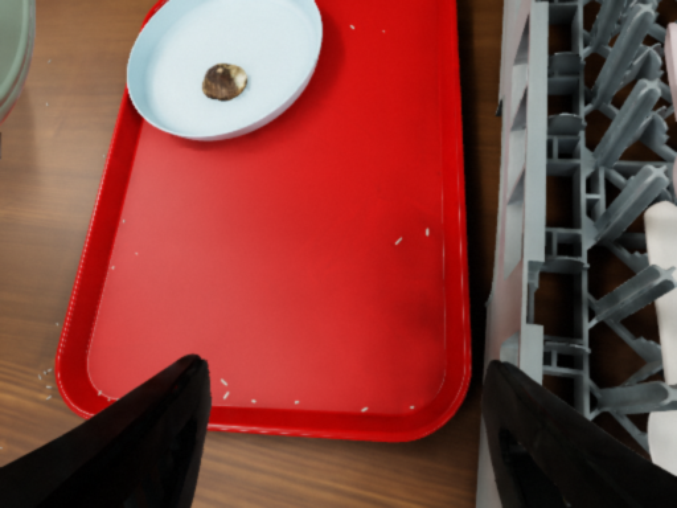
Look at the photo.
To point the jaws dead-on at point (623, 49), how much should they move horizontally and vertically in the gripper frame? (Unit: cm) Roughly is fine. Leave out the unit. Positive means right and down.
17, -5
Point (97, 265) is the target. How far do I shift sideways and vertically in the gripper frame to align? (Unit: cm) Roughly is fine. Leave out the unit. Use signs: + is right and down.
-21, 11
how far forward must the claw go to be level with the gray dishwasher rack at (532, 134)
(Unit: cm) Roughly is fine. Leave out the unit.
16
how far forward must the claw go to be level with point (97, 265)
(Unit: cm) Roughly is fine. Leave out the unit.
24
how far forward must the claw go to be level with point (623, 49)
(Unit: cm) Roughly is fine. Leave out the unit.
24
